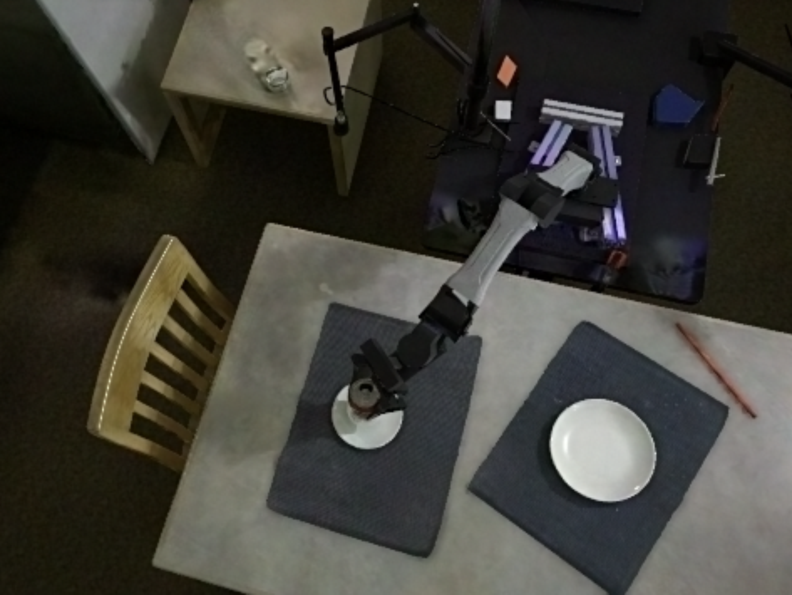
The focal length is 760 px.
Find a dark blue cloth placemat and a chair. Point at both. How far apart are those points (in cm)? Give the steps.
Dark blue cloth placemat: at (605, 550), depth ≈ 139.0 cm
Chair: at (114, 369), depth ≈ 144.0 cm
Difference in the image plane ≈ 97.1 cm
Depth difference = 144.0 - 139.0 = 5.0 cm
Straight-line distance = √(difference in the image plane² + depth difference²) = √(97.1² + 5.0²) = 97.2 cm
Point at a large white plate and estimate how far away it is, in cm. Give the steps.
Position in the image: (588, 441)
Edge pixels: (568, 484), (636, 415)
Span in pixels = √((636 - 568)² + (484 - 415)²) = 97 px
Physical span ≈ 19.3 cm
Depth = focal length · physical span / span in pixels = 760 · 19.3 / 97 = 151.2 cm
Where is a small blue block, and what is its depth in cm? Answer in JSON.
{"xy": [673, 101], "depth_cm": 176.6}
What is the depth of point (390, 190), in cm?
258.0
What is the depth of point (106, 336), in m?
2.42
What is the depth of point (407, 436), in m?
1.49
